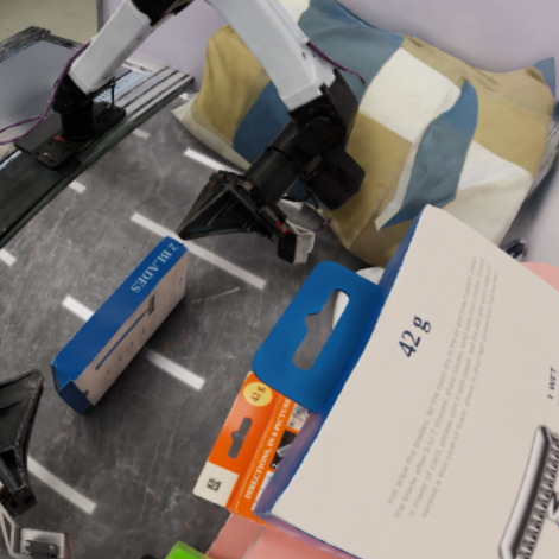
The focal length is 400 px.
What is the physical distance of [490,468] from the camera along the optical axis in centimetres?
8.4

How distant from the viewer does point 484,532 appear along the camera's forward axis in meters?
0.075

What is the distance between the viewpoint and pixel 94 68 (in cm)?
46.4

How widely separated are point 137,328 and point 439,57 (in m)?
0.580

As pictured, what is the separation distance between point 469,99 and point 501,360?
0.542 meters

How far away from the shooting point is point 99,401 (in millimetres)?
422

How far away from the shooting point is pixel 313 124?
1.357 feet

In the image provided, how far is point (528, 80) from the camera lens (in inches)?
18.33

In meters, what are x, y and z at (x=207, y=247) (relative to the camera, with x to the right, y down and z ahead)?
(-0.106, -0.047, 0.572)

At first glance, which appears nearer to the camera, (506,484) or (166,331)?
(506,484)

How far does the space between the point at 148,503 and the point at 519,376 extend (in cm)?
41.3

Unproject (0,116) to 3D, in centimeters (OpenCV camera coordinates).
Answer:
(-56.1, -32.5, 61.4)

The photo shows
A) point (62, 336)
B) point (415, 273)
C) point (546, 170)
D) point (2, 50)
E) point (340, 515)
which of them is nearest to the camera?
point (340, 515)

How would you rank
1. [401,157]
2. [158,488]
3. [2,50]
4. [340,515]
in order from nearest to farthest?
1. [340,515]
2. [158,488]
3. [401,157]
4. [2,50]

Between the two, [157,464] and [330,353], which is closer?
[330,353]

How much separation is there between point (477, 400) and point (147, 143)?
69.4 centimetres

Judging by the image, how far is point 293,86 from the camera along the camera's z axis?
15.52 inches

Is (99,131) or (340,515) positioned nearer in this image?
(340,515)

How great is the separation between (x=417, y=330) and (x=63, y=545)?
0.296 meters

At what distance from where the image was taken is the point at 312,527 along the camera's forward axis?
0.072m

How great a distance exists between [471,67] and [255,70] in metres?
0.352

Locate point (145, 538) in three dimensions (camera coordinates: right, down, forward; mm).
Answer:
(-140, 287, 355)

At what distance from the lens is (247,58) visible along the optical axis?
57.9 centimetres
